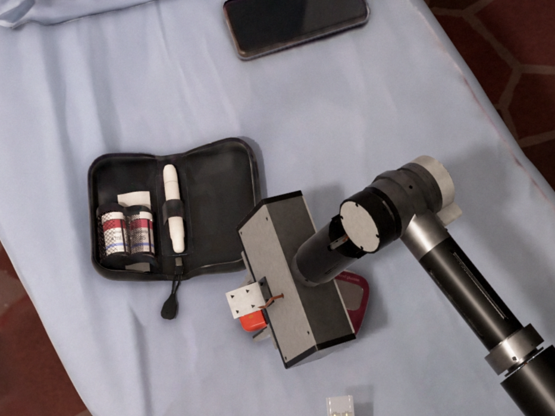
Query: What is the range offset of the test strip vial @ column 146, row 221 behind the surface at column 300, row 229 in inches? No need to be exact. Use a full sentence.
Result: Taking the surface at column 300, row 229 as the reference, the test strip vial @ column 146, row 221 is farther away by 6 inches.
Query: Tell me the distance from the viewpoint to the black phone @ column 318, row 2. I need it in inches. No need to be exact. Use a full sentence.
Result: The black phone @ column 318, row 2 lies at roughly 51 inches from the camera.
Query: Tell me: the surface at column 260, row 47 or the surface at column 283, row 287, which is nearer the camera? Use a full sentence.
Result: Looking at the surface at column 260, row 47 and the surface at column 283, row 287, what sits nearer the lens is the surface at column 283, row 287.
